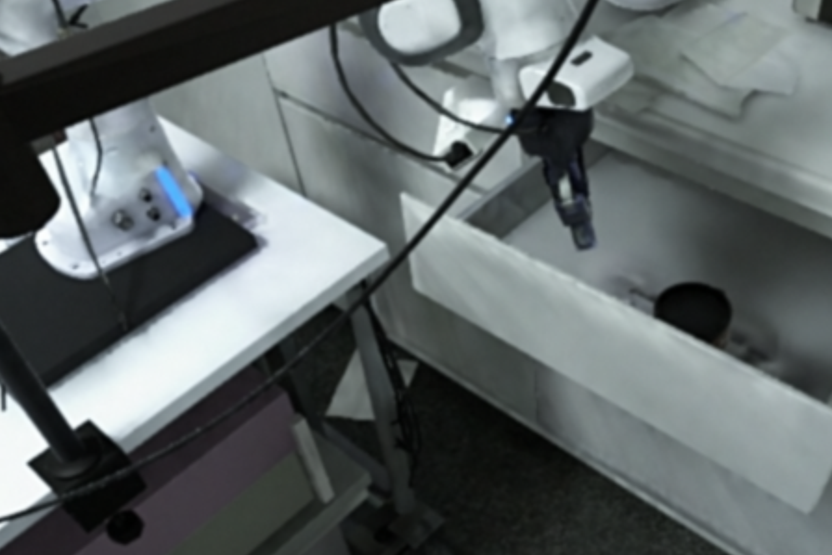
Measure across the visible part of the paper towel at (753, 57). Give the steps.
Actual size ≈ 13.6 cm
Edge pixels: (703, 37), (798, 75)
Size in pixels = √((798 − 703)² + (75 − 37)²) = 102 px
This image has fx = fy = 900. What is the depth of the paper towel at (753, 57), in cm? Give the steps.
Depth = focal length × actual size ÷ size in pixels = 900 × 13.6 ÷ 102 = 120.0 cm
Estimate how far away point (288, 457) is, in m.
1.36
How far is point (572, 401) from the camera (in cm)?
162.4
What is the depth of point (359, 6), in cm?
36.2
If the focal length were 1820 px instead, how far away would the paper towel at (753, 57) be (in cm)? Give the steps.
Depth = focal length × actual size ÷ size in pixels = 1820 × 13.6 ÷ 102 = 242.7 cm
